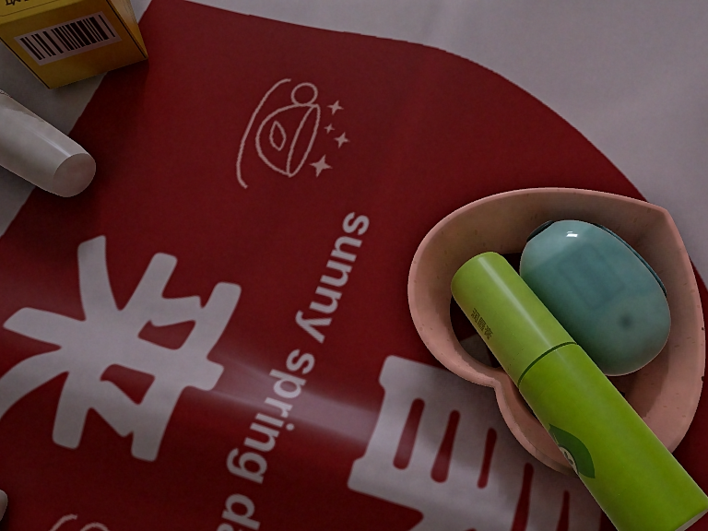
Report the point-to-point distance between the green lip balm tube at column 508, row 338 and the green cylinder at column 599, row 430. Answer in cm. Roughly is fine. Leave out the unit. 3
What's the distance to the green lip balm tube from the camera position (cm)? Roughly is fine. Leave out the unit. 14
